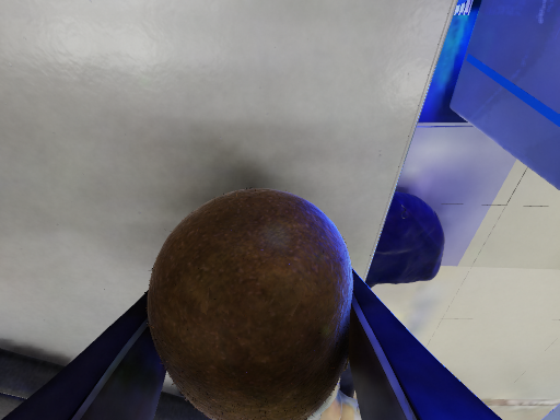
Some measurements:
> Which of the point at column 212, row 396 and the point at column 476, row 251 is the camera farther from?
That's the point at column 476, row 251.
> how about the kiwifruit at column 231, row 261, is it farther than 50 mm from the camera
Answer yes or no.
yes
> Which one is deeper in the image, the point at column 210, row 155 or the point at column 200, row 315?
It's the point at column 210, row 155.
> What's the depth of the point at column 293, row 220 in this frame? (Unit: mm)
Roughly 78 mm from the viewpoint.
> Would the point at column 221, row 381 be more than 40 mm from the camera in this shot? Answer yes or no.
yes
